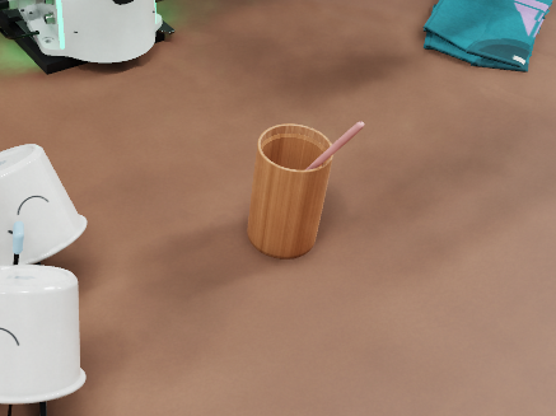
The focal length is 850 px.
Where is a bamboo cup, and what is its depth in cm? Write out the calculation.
Location: (286, 208)
Edges: (281, 259), (298, 124)
Size in pixels = sqrt((298 - 281)**2 + (259 - 124)**2) = 136 px
Real size ~ 14.8 cm
Distance = focal length * real size / size in pixels = 850 * 14.8 / 136 = 92.5 cm
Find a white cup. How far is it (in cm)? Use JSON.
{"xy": [6, 341], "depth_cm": 63.6}
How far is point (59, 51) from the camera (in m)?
1.15
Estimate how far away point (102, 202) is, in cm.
97.2
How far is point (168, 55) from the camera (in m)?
1.23
